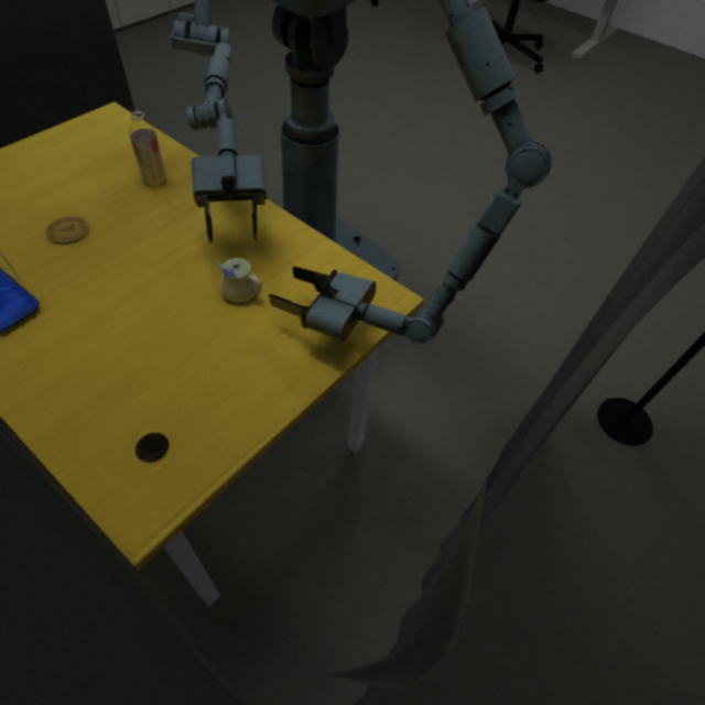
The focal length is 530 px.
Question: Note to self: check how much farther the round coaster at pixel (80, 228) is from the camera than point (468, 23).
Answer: 45.3 cm

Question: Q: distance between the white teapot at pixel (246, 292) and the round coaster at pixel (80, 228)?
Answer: 48.3 cm

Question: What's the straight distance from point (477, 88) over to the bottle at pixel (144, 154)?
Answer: 86.5 cm

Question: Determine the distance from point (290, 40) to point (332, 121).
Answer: 23.5 cm

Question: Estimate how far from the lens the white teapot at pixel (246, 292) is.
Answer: 117.8 cm

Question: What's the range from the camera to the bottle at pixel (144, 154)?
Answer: 134.4 cm

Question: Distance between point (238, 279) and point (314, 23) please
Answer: 58.8 cm

